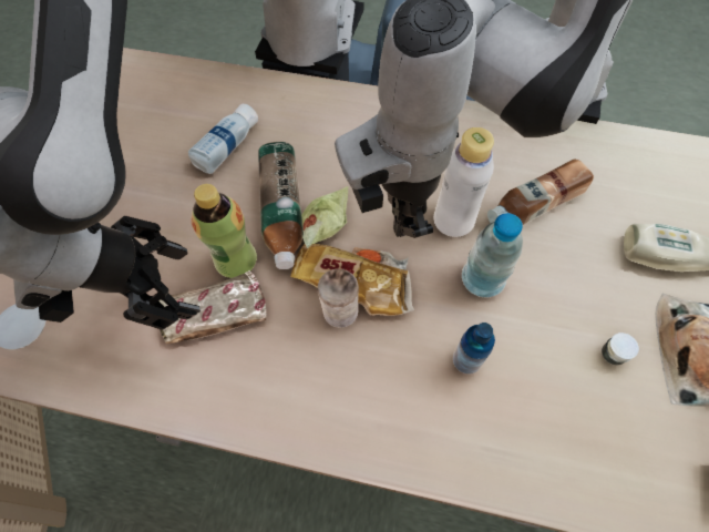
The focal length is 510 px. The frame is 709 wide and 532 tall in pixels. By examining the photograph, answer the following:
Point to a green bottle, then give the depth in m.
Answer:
(219, 235), 0.690 m

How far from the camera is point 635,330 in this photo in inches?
29.89

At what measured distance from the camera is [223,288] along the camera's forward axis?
0.77 metres

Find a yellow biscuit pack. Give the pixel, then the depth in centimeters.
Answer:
(390, 300), 75.1 centimeters

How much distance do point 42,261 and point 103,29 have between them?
0.23 metres

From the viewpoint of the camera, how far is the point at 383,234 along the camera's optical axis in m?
0.84

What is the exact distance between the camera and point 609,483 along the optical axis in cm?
66.2

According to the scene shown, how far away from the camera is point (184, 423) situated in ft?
2.31

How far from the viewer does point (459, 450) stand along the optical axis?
68.3 cm

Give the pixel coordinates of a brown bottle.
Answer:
(545, 192)

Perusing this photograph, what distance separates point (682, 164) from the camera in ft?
2.96

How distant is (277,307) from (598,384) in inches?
18.73

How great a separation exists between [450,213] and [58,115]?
0.54 m

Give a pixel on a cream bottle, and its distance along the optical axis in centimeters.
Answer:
[666,246], 77.1 centimeters

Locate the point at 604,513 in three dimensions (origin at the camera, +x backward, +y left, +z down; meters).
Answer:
(-0.646, -0.314, 0.311)

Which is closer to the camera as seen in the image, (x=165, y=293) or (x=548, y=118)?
(x=548, y=118)

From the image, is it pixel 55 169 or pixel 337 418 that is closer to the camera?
pixel 55 169

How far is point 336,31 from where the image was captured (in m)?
0.98

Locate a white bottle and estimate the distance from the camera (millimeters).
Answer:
[464, 203], 749 millimeters

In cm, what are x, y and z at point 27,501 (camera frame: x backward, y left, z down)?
(-118.6, 75.6, 54.3)

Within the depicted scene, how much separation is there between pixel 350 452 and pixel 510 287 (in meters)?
0.34

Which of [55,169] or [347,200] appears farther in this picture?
[347,200]
